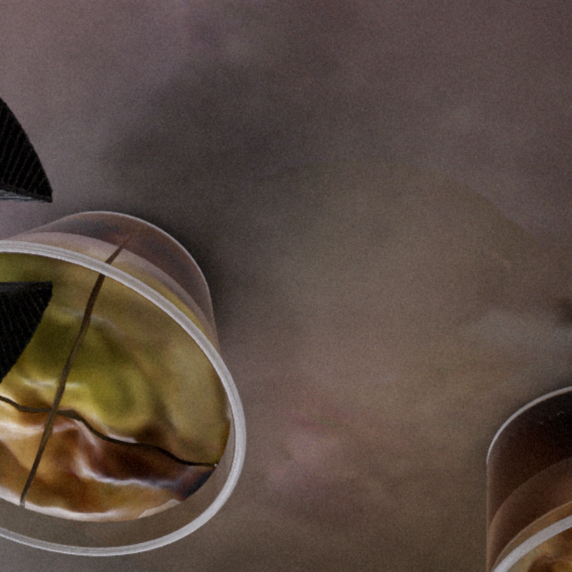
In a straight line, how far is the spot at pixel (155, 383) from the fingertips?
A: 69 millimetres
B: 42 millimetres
A
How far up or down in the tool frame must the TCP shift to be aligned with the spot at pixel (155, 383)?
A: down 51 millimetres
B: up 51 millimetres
A
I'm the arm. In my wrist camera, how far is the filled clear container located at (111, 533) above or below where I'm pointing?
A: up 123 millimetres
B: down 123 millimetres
B
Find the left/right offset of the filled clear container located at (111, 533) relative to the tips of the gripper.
Right 13 millimetres
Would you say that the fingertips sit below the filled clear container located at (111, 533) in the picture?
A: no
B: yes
A
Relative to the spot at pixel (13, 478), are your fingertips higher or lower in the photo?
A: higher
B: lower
A
